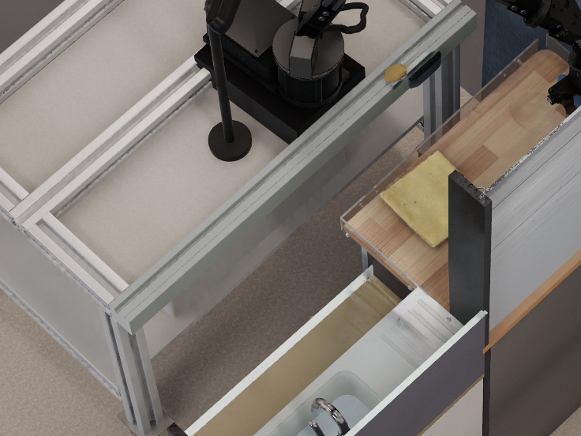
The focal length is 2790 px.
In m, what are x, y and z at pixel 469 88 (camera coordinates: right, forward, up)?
(0.281, 4.387, 0.203)

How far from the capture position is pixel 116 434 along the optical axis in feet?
13.585

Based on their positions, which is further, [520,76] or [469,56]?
[469,56]

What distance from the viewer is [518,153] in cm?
373.9

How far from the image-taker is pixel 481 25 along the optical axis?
174.83 inches

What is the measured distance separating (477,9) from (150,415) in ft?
2.946

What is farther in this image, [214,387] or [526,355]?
[214,387]

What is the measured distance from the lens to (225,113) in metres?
3.744

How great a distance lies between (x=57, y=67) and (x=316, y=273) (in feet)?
1.919

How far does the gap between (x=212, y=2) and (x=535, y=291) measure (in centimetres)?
58.3

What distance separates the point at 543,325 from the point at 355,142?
0.536 m

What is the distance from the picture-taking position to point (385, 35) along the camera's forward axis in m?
3.897

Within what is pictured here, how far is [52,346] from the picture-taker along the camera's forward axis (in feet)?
13.829

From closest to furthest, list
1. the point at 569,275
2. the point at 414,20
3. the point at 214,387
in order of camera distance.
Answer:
the point at 569,275, the point at 414,20, the point at 214,387

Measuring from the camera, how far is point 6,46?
4471 millimetres

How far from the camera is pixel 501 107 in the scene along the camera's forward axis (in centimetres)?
377.4

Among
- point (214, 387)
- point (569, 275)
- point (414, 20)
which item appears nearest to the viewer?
point (569, 275)

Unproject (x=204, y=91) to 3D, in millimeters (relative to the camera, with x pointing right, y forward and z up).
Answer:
(-120, 3859, 175)

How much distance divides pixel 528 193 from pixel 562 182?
0.082 metres

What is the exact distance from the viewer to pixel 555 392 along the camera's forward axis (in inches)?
156.66

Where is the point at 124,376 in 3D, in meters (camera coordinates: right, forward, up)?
(-0.234, 3.923, -0.223)

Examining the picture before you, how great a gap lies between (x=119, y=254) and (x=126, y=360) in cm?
15.8
